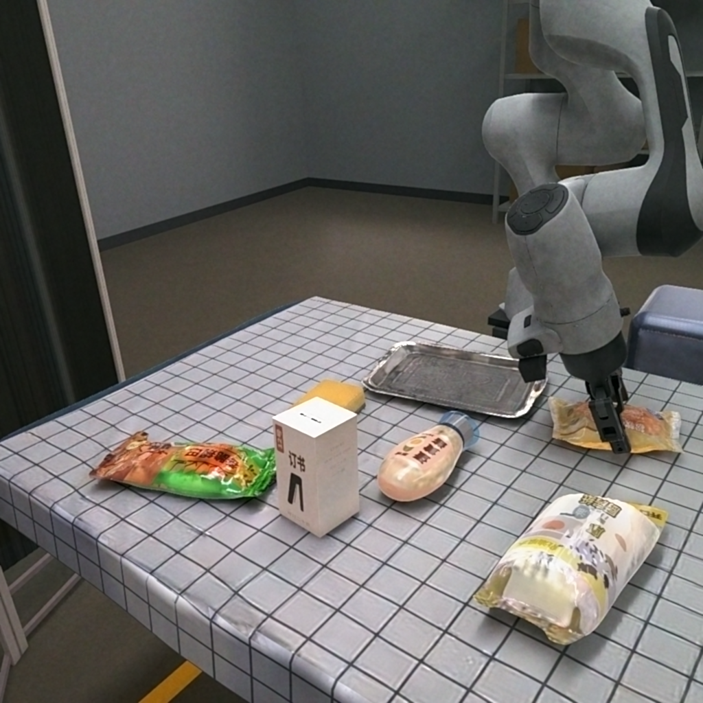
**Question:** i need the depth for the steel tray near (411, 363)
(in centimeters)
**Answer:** 109.3 centimetres

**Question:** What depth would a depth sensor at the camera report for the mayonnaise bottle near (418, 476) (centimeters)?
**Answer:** 75.4 centimetres

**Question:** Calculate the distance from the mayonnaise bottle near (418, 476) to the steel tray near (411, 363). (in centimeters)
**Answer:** 36.1 centimetres

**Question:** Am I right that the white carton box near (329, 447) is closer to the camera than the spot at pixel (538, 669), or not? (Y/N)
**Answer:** N

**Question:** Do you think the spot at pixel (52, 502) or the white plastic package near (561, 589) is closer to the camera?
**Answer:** the white plastic package near (561, 589)

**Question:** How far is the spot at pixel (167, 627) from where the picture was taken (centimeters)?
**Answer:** 68.8 centimetres

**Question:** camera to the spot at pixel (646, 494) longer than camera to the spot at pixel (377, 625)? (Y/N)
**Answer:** Y

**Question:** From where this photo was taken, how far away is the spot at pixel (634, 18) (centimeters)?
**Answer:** 69.3 centimetres

